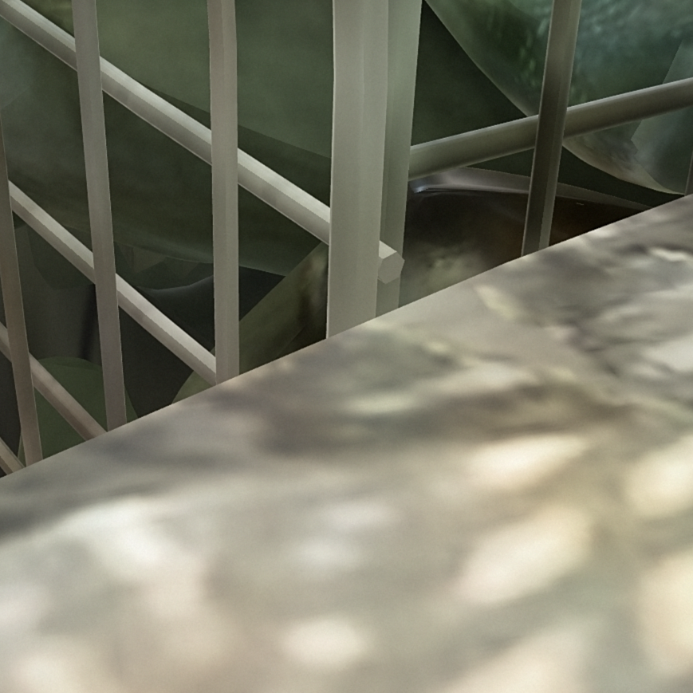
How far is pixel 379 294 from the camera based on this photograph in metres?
0.222

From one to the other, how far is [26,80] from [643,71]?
0.455 feet

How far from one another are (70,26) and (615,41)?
11.7 cm

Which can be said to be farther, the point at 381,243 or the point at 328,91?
the point at 328,91

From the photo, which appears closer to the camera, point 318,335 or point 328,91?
point 318,335

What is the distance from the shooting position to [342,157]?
190mm

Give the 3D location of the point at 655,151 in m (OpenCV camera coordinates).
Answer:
(0.066, -0.042, 0.286)

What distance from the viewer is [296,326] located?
30.6 centimetres

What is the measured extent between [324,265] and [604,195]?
7.0cm

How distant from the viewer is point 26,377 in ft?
1.091

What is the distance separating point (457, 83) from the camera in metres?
0.347

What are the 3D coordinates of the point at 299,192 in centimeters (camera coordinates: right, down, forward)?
(-0.8, -2.5, 22.2)

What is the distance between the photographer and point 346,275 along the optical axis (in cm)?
20.0

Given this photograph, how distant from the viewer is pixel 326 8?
0.328 metres

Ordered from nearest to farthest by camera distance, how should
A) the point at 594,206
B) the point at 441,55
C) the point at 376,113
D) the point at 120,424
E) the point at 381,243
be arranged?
the point at 376,113 → the point at 381,243 → the point at 120,424 → the point at 594,206 → the point at 441,55

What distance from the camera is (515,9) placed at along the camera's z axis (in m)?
0.292

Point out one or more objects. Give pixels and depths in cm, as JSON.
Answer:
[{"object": "grey wire basket", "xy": [364, 162], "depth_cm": 18.9}]
